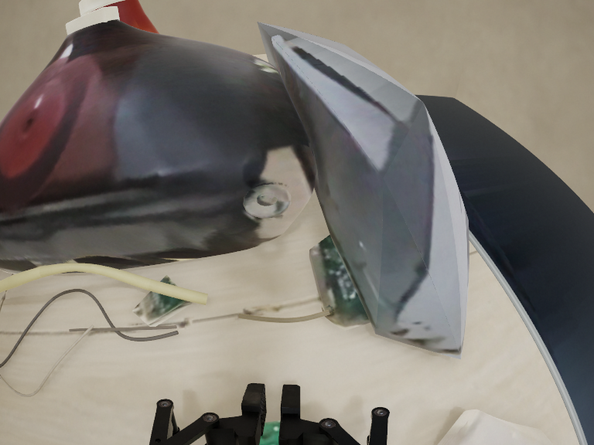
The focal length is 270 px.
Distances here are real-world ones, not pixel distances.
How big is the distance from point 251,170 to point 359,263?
0.235 ft

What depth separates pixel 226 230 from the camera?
15.3 centimetres

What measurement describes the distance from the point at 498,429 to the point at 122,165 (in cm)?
23.0

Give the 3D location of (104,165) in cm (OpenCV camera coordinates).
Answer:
(-10.1, -3.0, 11.5)

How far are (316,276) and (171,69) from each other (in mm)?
162

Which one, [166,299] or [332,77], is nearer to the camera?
[332,77]

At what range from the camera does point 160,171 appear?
0.403 feet

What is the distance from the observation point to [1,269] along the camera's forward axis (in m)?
0.143

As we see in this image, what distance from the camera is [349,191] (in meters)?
0.112

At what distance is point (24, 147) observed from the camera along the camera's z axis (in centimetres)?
10.6

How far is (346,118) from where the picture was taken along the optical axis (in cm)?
10.0

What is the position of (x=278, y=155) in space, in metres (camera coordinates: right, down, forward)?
(-0.010, -0.036, 0.144)

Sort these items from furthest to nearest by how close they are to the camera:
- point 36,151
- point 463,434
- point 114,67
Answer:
point 114,67, point 36,151, point 463,434

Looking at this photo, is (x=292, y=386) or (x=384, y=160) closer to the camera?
(x=384, y=160)

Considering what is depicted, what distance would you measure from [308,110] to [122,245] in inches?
5.59

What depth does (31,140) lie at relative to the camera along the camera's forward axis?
10.7 centimetres

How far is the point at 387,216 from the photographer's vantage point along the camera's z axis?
85 millimetres
